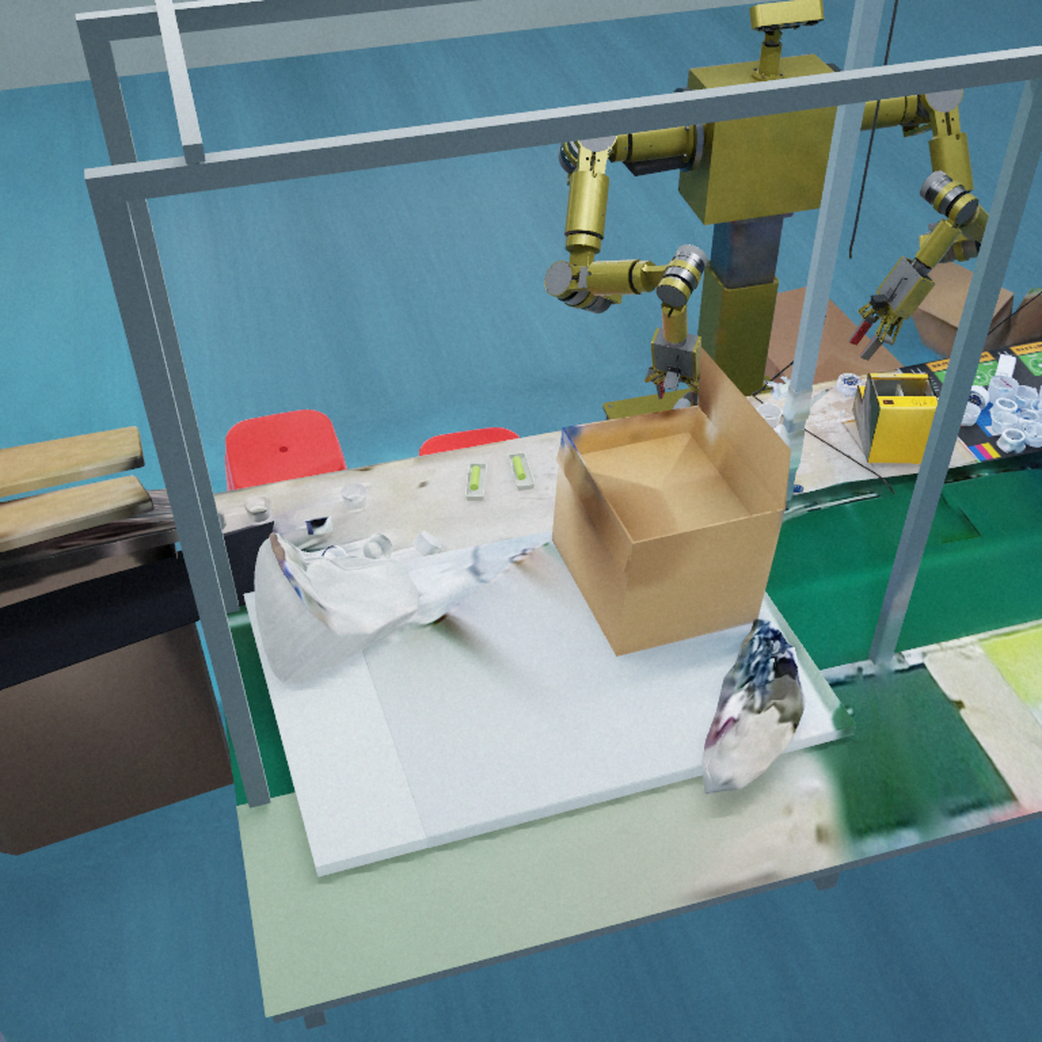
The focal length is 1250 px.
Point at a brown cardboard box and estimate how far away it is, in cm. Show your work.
Location: (641, 563)
Endpoints: (627, 416), (743, 625)
Span in the image = sqrt((743 - 627)^2 + (625 - 416)^2) = 239 px
Real span ≈ 42.7 cm
Depth = focal length * real span / span in the image = 1250 * 42.7 / 239 = 223.3 cm
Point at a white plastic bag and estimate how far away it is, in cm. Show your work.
Location: (307, 615)
Endpoints: (255, 602), (390, 631)
Span in the image = sqrt((390 - 255)^2 + (631 - 602)^2) = 138 px
Real span ≈ 24.0 cm
Depth = focal length * real span / span in the image = 1250 * 24.0 / 138 = 217.4 cm
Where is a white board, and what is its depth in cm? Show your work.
Location: (537, 718)
Endpoints: (281, 735), (790, 629)
Span in the image = sqrt((790 - 281)^2 + (735 - 629)^2) = 520 px
Real span ≈ 89.4 cm
Depth = focal length * real span / span in the image = 1250 * 89.4 / 520 = 214.9 cm
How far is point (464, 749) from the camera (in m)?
2.032
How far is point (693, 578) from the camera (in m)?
2.104
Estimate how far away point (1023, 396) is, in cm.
275.3
